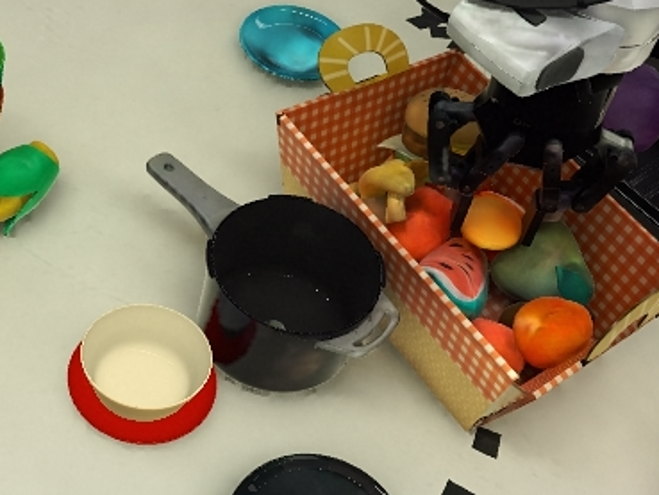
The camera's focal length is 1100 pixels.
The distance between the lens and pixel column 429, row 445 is 74 centimetres.
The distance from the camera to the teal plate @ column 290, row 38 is 98 centimetres.
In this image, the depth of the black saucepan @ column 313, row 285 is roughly 80 centimetres.
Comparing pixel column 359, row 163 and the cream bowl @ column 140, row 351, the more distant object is pixel column 359, row 163.
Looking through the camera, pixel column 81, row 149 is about 84 centimetres away.
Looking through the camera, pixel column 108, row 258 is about 78 centimetres away.
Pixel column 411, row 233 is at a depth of 80 centimetres.
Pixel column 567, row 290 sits 78 centimetres from the camera.
